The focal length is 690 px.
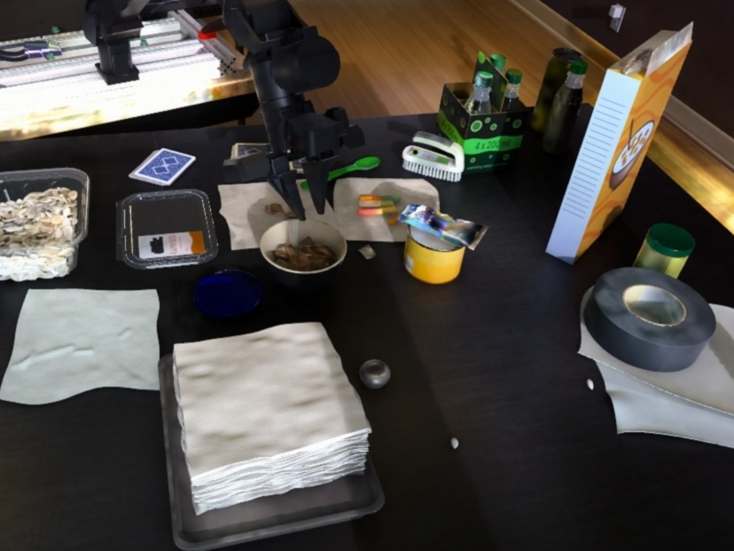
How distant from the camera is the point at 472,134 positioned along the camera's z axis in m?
1.137

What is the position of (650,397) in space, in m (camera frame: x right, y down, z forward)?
(0.341, 0.148, 0.844)

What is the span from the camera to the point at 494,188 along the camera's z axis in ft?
3.824

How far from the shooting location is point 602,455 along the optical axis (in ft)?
2.545

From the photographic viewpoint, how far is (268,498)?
0.663 m

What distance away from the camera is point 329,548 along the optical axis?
660 mm

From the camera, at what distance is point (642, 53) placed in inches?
34.22

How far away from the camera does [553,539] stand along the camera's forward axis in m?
0.692

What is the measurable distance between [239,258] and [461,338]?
326mm

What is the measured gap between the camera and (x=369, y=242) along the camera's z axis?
3.353 ft

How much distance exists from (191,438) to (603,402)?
48.7cm

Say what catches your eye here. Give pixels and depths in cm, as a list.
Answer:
- napkin tray (268, 515): 65.0 cm
- orange cereal box (610, 172): 94.0 cm

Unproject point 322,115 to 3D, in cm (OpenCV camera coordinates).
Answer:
(-5.5, -19.5, 84.3)

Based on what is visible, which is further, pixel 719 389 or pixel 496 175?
pixel 496 175

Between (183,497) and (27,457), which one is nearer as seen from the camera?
(183,497)

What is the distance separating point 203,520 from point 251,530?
4.6cm

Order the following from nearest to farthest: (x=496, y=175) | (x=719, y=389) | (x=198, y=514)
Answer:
(x=198, y=514), (x=719, y=389), (x=496, y=175)

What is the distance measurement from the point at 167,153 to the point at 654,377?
2.644ft
